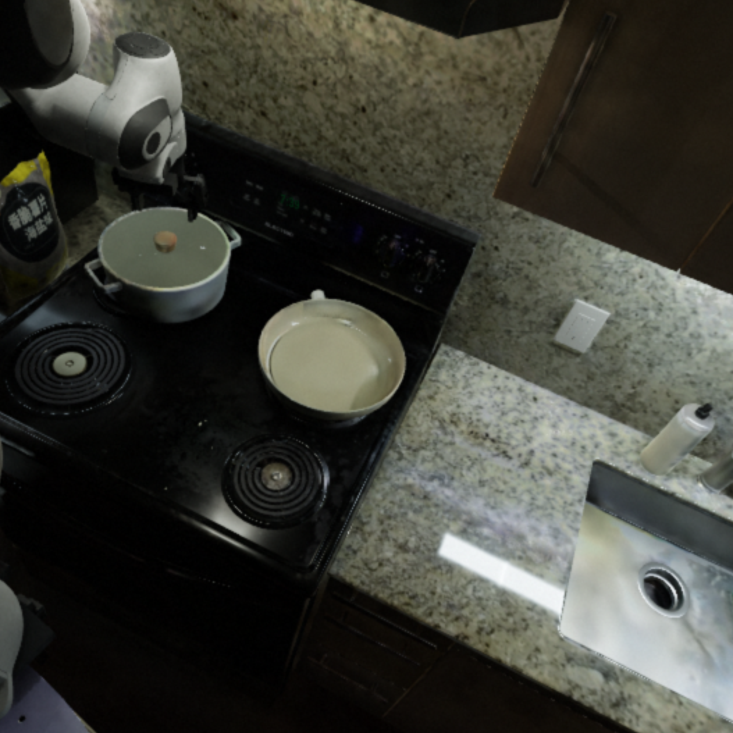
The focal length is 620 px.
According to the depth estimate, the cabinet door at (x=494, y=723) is 129.5 centimeters from the camera.
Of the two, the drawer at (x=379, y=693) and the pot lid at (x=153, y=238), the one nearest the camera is the pot lid.
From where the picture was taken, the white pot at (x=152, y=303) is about 116.6 centimeters away.
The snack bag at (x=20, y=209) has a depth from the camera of 116.0 centimeters.
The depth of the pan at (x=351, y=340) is 128.8 centimeters.
